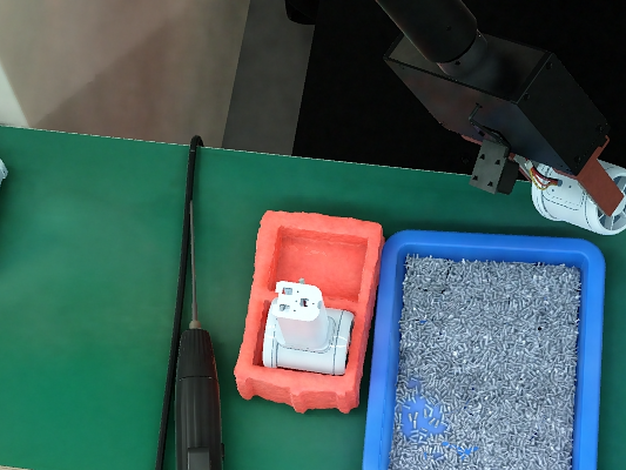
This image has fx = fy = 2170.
| the blue screw tray at pixel (523,246) depth | 172 centimetres |
| the spot at pixel (290,103) vs the black corded screwdriver at pixel (196,369) nearer | the black corded screwdriver at pixel (196,369) |
| range to the spot at pixel (386,190) | 179 centimetres |
| the spot at pixel (270,279) depth value | 172 centimetres |
| the spot at pixel (391,384) z distance from camera | 170 centimetres |
| the spot at pixel (543,108) camera range | 145 centimetres |
| the spot at pixel (354,38) z distance from camera | 234 centimetres |
| lens-to-spot at pixel (177,194) distance | 180 centimetres |
